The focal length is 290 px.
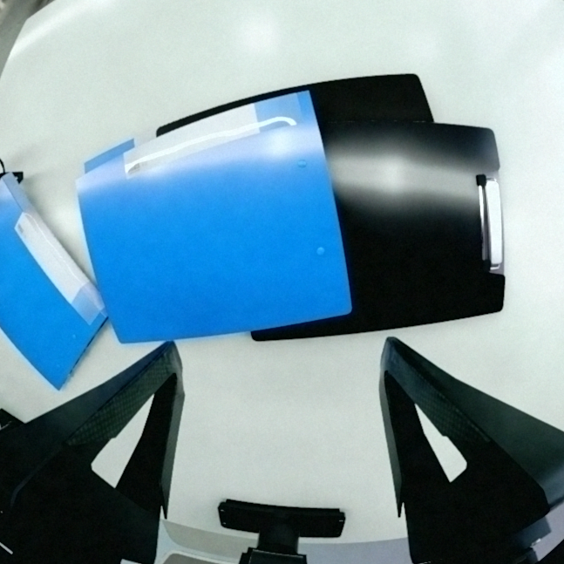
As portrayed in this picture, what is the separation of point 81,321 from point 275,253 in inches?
11.45

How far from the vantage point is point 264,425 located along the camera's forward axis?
33.9 cm

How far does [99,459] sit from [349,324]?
1.678 ft

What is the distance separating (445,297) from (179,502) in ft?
1.73

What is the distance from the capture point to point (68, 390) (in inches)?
14.73

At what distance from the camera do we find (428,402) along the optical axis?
0.06 m

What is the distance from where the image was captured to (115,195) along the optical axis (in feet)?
0.93

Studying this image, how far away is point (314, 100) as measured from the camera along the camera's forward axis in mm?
261

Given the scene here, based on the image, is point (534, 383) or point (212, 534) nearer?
point (534, 383)

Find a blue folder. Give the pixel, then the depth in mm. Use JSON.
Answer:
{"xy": [29, 254], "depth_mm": 305}

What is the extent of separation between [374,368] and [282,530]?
279mm

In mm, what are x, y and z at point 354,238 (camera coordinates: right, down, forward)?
(73, -44, 281)

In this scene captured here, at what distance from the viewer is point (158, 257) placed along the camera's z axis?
0.965ft

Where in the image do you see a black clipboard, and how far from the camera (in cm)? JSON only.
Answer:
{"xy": [406, 216], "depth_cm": 27.2}

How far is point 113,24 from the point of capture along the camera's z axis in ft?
0.97

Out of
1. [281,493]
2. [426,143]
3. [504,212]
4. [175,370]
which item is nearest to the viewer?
[175,370]

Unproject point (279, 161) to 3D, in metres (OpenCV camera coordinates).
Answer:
(-0.003, -0.112, 0.252)

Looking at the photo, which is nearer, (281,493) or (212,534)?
(281,493)

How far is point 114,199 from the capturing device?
285 mm
